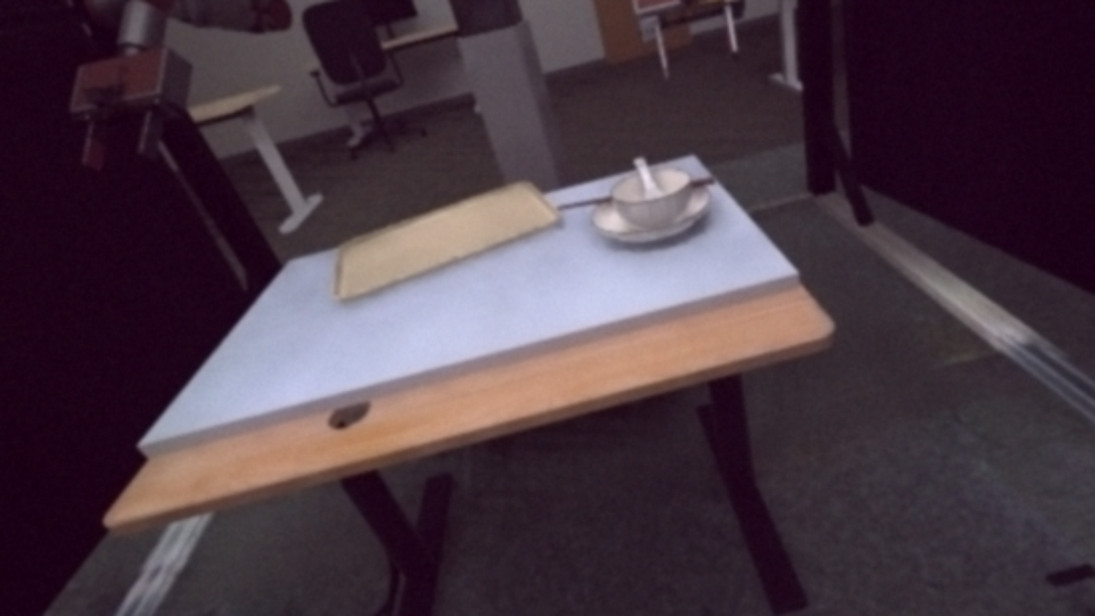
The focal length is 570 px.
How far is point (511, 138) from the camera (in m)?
1.334
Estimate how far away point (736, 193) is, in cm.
240.1
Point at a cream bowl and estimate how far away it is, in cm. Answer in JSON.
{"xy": [648, 211], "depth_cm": 76.6}
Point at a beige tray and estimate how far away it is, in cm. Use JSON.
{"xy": [354, 269], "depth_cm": 97.2}
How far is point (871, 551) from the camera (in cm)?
99.0
